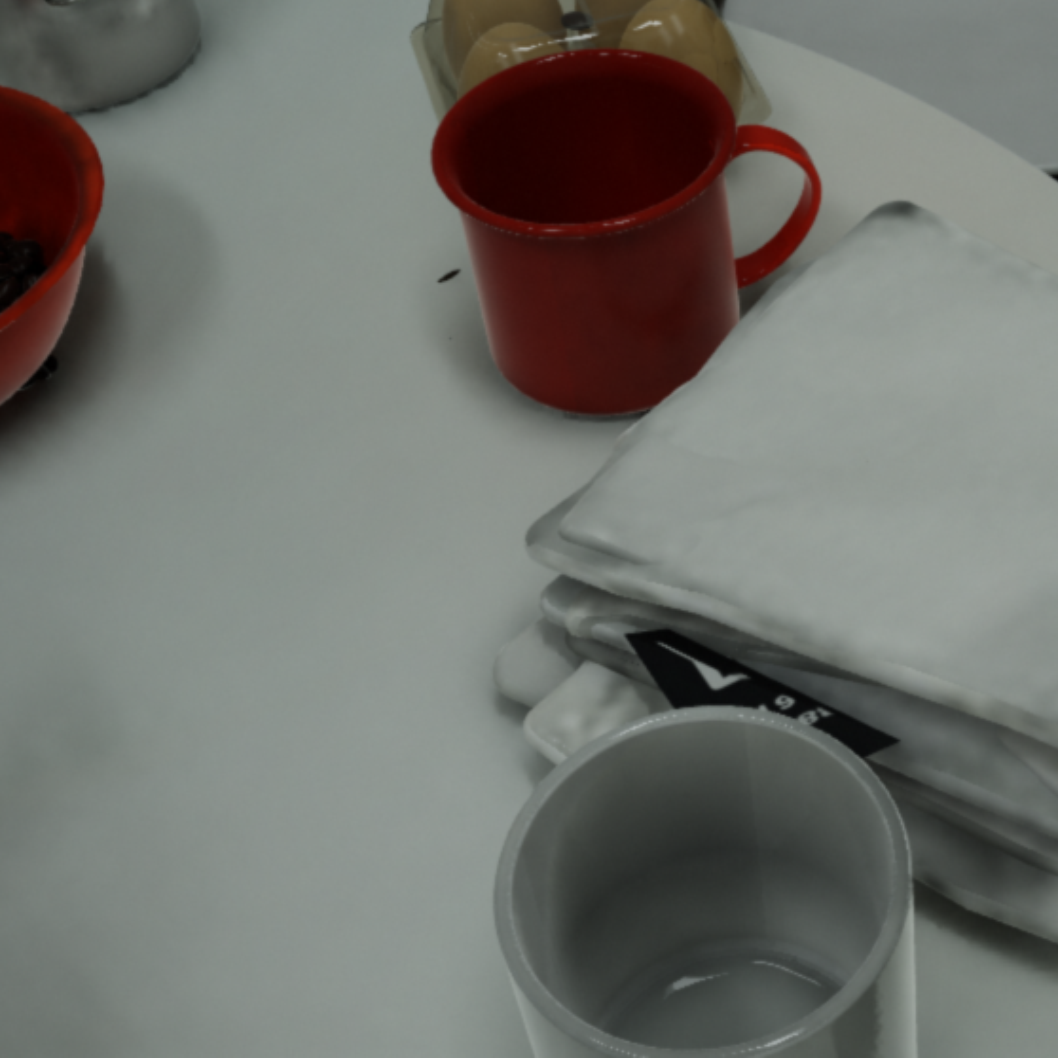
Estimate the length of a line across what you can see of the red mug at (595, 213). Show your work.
Real span ≈ 10.7 cm
Opposite edges: (489, 347), (705, 76)
Apparent span = √((705 − 489)² + (347 − 76)²) = 347 px
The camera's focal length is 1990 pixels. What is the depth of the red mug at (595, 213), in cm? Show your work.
Depth = focal length × real span ÷ apparent span = 1990 × 10.7 ÷ 347 = 61.4 cm
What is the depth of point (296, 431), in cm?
62.3
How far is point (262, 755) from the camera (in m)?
0.54
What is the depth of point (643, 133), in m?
0.63
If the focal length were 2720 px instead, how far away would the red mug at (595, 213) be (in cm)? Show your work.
Depth = focal length × real span ÷ apparent span = 2720 × 10.7 ÷ 347 = 83.9 cm
